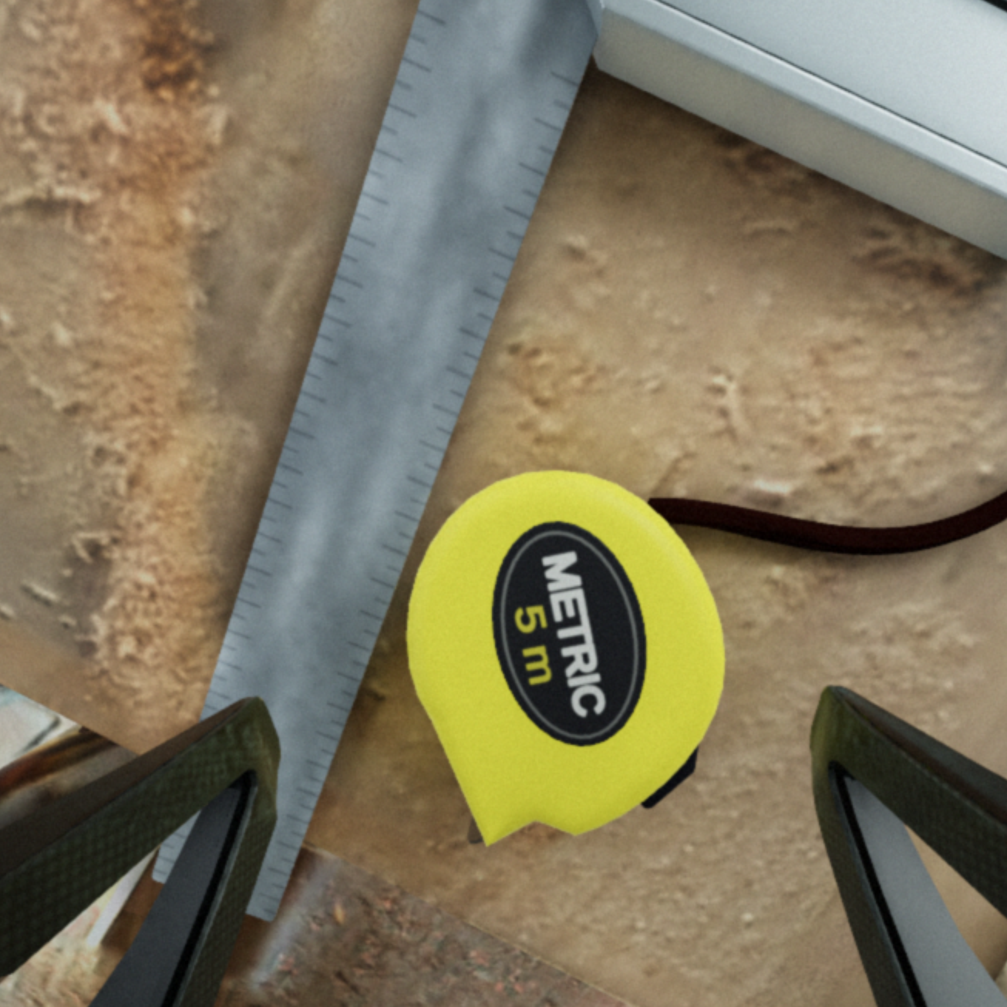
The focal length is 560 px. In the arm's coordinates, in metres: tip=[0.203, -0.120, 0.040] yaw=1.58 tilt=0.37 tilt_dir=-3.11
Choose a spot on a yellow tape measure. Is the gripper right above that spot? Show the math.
Yellow tape measure: pixel (549, 585)
Going straight down, the gripper lands at: (543, 666)
Offset right in the picture ≈ 0.002 m
Offset up in the picture ≈ 0.019 m
Picture right, in the arm's axes = (cos(yaw), sin(yaw)) = (cos(1.58), sin(1.58)) = (-0.009, 1.000)
Picture up, in the arm's axes = (-sin(yaw), cos(yaw)) = (-1.000, -0.009)
Move = offset right · picture right + offset up · picture up = 0.002 · (-0.009, 1.000) + 0.019 · (-1.000, -0.009) = (-0.019, 0.002) m
New position = tip + move = (0.203, -0.120) + (-0.019, 0.002) = (0.184, -0.118) m
Length of the move = √((-0.019)² + 0.002²) = 0.019 m
Lined up (within 0.02 m)? 0.019 < 0.02, so yes
